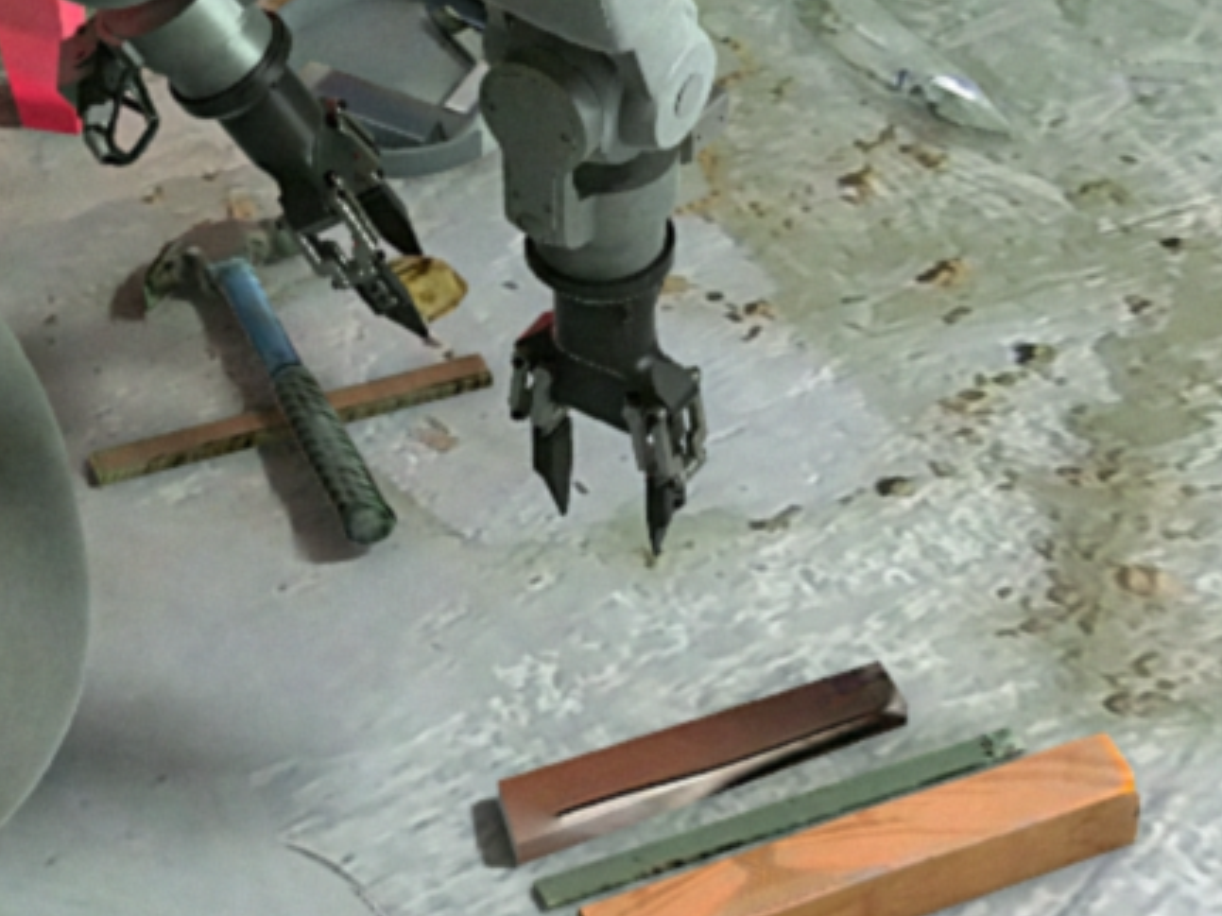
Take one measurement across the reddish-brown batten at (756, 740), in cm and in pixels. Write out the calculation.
Actual span ~ 23.2 cm
Endpoints: (505, 824), (901, 692)
Apparent span = sqrt((901 - 505)**2 + (824 - 692)**2) = 417 px
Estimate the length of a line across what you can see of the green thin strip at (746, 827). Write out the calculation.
Actual span ~ 28.2 cm
Endpoints: (539, 896), (1020, 737)
Apparent span = sqrt((1020 - 539)**2 + (896 - 737)**2) = 507 px
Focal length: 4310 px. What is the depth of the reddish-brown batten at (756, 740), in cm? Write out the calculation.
Depth = focal length * actual span / apparent span = 4310 * 23.2 / 417 = 239.8 cm
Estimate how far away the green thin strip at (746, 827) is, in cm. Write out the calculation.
Depth = focal length * actual span / apparent span = 4310 * 28.2 / 507 = 239.7 cm
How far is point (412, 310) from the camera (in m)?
2.397
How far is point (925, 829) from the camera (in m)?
2.246
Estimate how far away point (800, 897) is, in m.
2.214
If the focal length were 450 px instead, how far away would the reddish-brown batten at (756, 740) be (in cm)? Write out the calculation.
Depth = focal length * actual span / apparent span = 450 * 23.2 / 417 = 25.0 cm
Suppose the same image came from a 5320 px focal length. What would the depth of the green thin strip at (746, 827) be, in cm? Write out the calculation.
Depth = focal length * actual span / apparent span = 5320 * 28.2 / 507 = 295.9 cm
